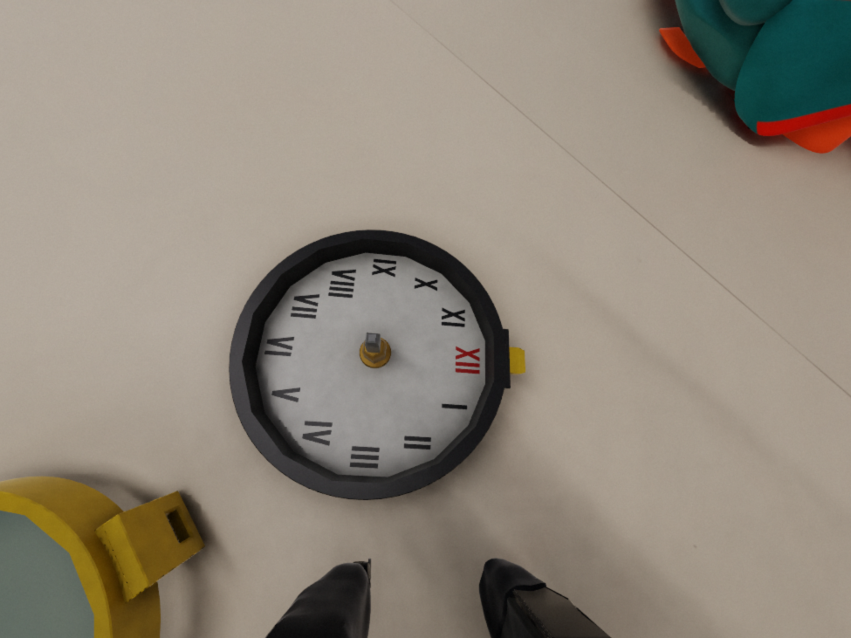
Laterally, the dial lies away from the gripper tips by 27 millimeters left.
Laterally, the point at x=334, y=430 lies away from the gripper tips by 32 millimeters left.
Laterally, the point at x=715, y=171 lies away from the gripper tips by 178 millimeters right.
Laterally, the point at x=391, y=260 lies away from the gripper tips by 13 millimeters left.
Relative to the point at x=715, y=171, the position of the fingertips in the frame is lower.
